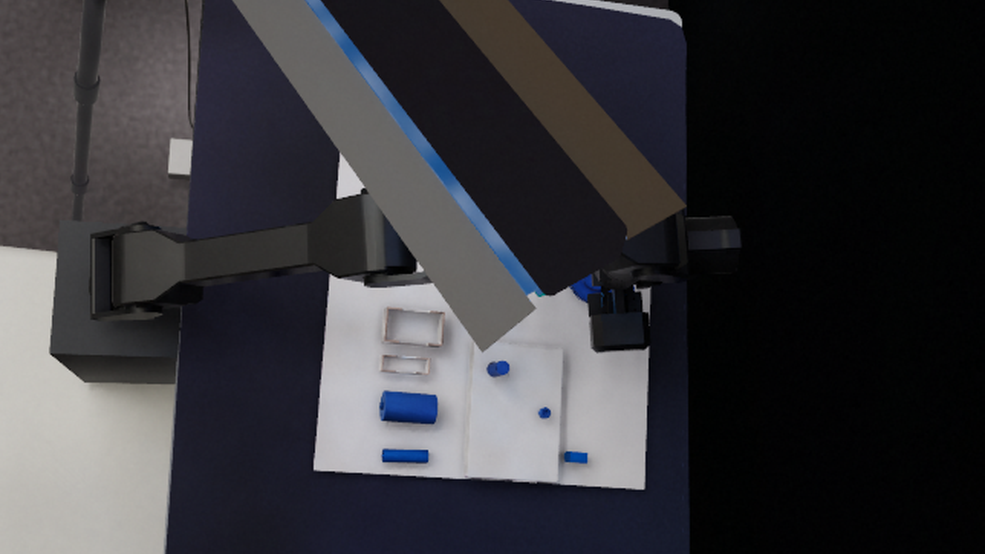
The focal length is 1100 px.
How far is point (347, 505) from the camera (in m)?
1.187
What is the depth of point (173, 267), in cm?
101.1
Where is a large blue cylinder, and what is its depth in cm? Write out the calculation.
Position in the image: (406, 403)
Edge pixels: (379, 405), (437, 409)
Size in pixels = sqrt((437 - 379)**2 + (409 - 405)**2) = 58 px
True size ~ 6.2 cm
Distance = focal length * true size / size in pixels = 1100 * 6.2 / 58 = 117.6 cm
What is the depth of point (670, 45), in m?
1.395
